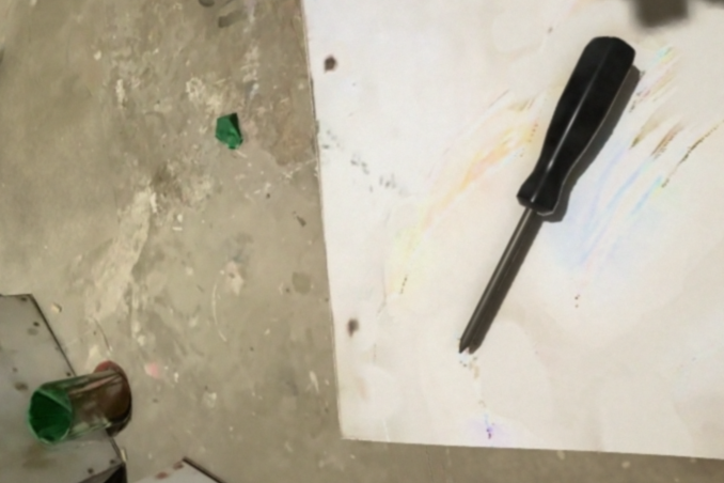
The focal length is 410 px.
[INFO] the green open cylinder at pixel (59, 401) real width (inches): 3.9
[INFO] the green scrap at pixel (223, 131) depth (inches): 25.9
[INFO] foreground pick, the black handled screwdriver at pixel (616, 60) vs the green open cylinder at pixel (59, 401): black handled screwdriver
